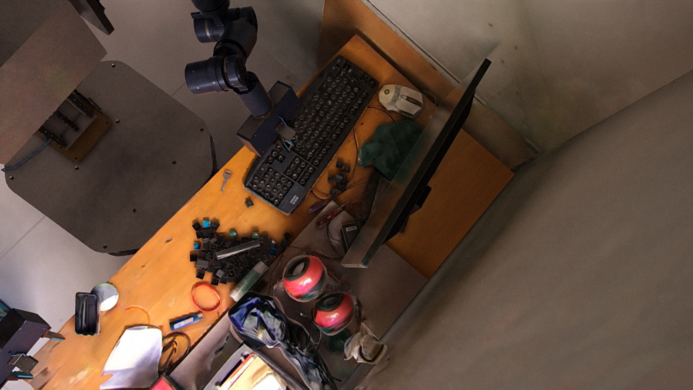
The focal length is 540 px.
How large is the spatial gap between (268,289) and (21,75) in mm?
700

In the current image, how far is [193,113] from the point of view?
1.77 m

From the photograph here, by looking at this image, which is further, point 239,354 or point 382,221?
point 239,354

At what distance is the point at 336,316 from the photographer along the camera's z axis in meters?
1.17

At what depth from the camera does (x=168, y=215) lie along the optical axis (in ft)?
5.59

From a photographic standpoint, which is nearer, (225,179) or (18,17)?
(18,17)

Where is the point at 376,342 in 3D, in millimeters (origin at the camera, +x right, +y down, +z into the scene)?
(59, 291, 1058)

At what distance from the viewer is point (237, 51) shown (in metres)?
1.12

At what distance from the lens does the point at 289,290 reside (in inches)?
47.08

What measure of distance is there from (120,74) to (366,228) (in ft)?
3.51

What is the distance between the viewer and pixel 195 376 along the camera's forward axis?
1.27 metres

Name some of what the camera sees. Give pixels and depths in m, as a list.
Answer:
- black tray [86,312]: 1.266 m
- white paper [137,368]: 1.264 m
- black monitor [439,134]: 1.074 m
- rounded ornament [307,282]: 1.179 m

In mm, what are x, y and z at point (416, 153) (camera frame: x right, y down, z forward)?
(160, -96, 1234)

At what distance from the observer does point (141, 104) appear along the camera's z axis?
1763 millimetres

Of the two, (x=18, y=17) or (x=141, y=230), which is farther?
(x=141, y=230)

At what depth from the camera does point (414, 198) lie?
1.09 metres

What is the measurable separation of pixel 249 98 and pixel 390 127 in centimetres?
45.2

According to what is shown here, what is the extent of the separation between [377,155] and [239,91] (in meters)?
0.45
